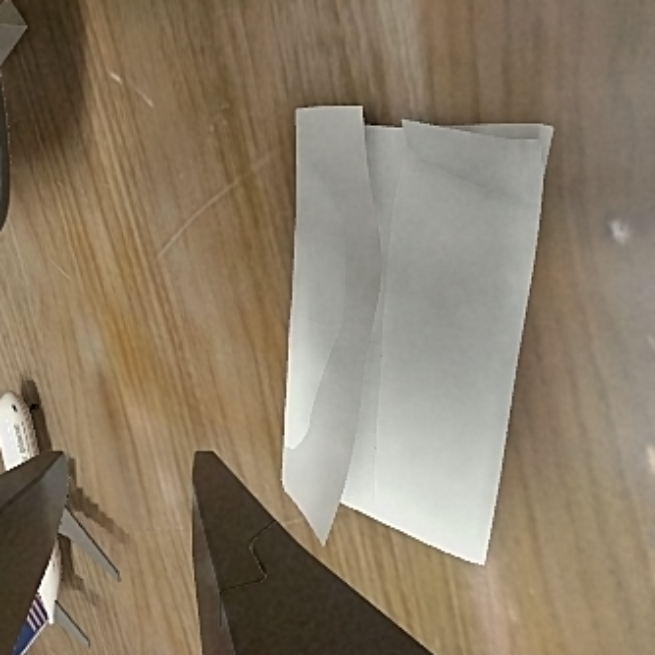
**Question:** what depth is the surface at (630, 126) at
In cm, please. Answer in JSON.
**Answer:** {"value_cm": 16.5}

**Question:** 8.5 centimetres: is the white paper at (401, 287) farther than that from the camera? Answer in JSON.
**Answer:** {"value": true}

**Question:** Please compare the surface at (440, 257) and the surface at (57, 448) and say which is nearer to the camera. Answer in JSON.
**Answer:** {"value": "surface at (440, 257)"}

